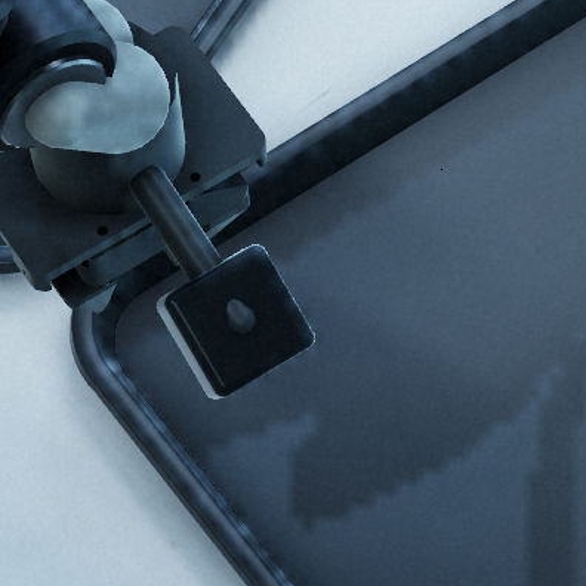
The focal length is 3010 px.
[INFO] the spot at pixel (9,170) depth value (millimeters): 1108
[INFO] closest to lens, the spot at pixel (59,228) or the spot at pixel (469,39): spot at pixel (59,228)
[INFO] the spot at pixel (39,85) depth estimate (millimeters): 991
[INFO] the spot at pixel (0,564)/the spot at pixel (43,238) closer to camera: spot at pixel (43,238)
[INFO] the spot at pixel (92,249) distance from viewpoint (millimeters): 1093
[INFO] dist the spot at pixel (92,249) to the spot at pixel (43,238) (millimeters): 18
